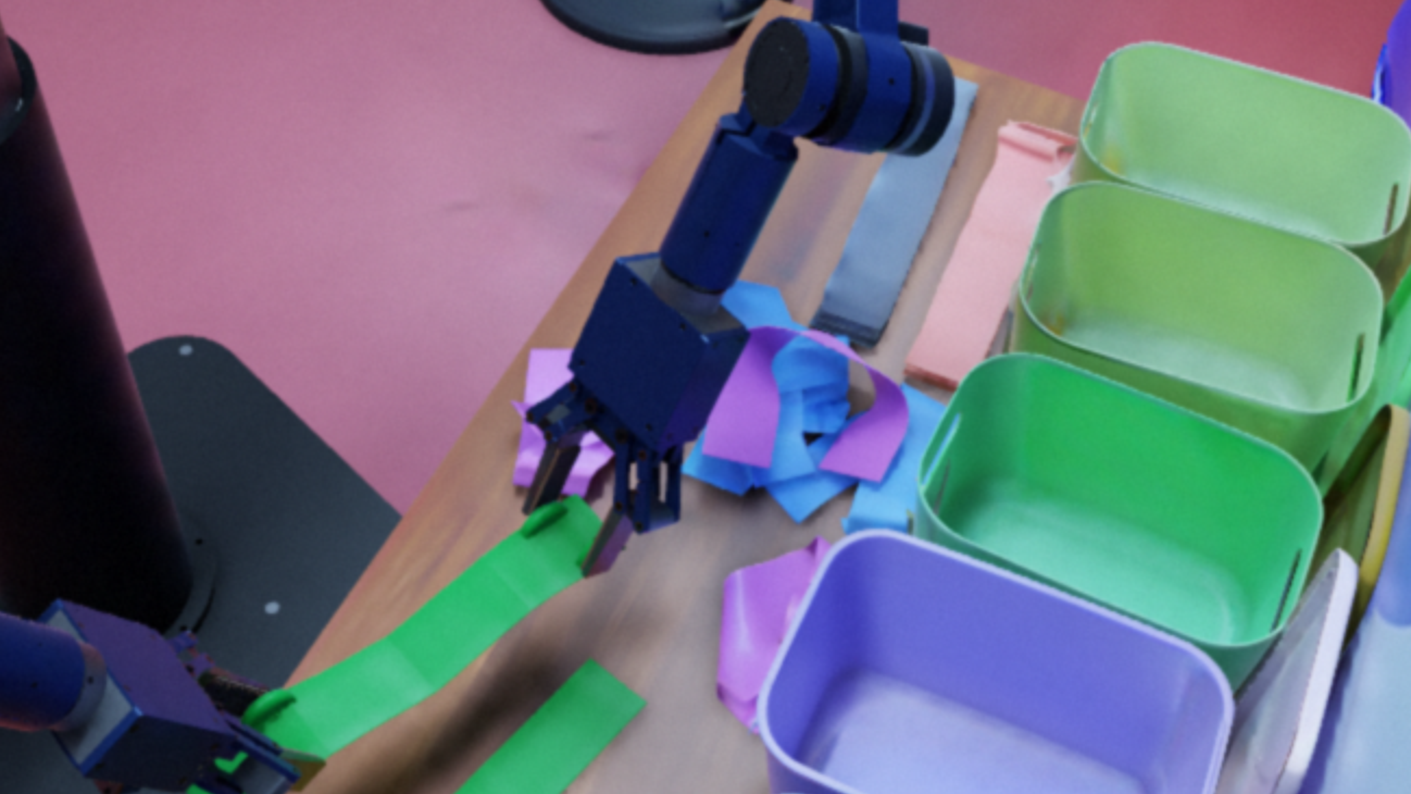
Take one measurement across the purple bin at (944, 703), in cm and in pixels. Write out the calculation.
Real size ≈ 25.5 cm
Opposite edges: (780, 647), (1215, 785)
Size in pixels = sqrt((1215 - 780)^2 + (785 - 647)^2) = 456 px
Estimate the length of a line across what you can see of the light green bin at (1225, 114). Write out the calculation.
Real size ≈ 24.9 cm
Opposite edges: (1084, 113), (1410, 190)
Size in pixels = sqrt((1410 - 1084)^2 + (190 - 113)^2) = 335 px
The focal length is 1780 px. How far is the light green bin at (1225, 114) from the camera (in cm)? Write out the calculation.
Depth = focal length * real size / size in pixels = 1780 * 24.9 / 335 = 132.3 cm
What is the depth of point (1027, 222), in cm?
144.4
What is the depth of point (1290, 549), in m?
1.150
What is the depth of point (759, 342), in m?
1.293
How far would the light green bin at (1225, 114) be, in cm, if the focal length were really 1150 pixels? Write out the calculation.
Depth = focal length * real size / size in pixels = 1150 * 24.9 / 335 = 85.5 cm
